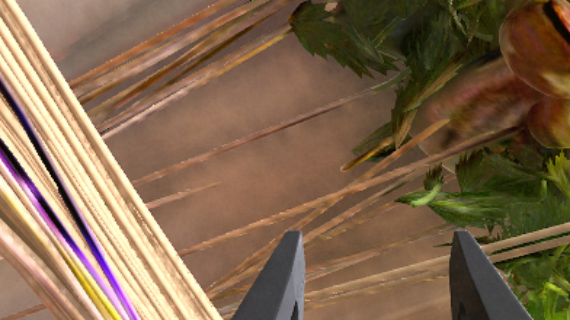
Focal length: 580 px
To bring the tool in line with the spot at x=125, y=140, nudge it left.
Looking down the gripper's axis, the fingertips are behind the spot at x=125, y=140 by 107 mm.
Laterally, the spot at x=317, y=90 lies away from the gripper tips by 22 mm left.
